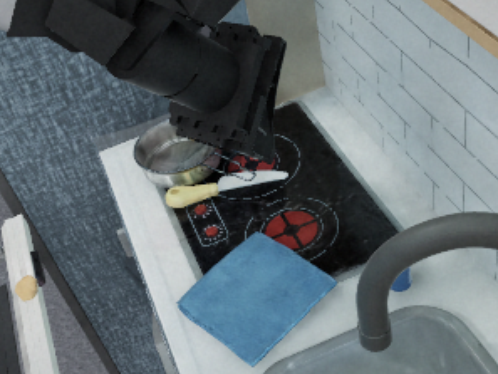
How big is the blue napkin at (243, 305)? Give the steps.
Actual size: about 11.0 cm
Opposite edges: (213, 336), (296, 253)
Apparent size = sqrt((296 - 213)^2 + (336 - 253)^2) = 117 px
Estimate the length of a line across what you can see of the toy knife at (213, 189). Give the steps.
Actual size: about 13.0 cm
Opposite edges: (166, 199), (288, 174)
Apparent size = sqrt((288 - 166)^2 + (199 - 174)^2) = 125 px
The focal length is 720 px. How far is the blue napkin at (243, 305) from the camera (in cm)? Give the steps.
Distance from the camera = focal length * actual size / apparent size = 720 * 11.0 / 117 = 67.7 cm
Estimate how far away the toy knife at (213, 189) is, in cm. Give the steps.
Distance from the camera = focal length * actual size / apparent size = 720 * 13.0 / 125 = 74.9 cm
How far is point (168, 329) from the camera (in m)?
0.652
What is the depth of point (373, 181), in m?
0.722
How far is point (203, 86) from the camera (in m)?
0.554
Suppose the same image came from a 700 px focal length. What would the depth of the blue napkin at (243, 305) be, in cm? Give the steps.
Distance from the camera = focal length * actual size / apparent size = 700 * 11.0 / 117 = 65.8 cm
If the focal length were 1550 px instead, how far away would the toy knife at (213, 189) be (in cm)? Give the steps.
Distance from the camera = focal length * actual size / apparent size = 1550 * 13.0 / 125 = 161.2 cm
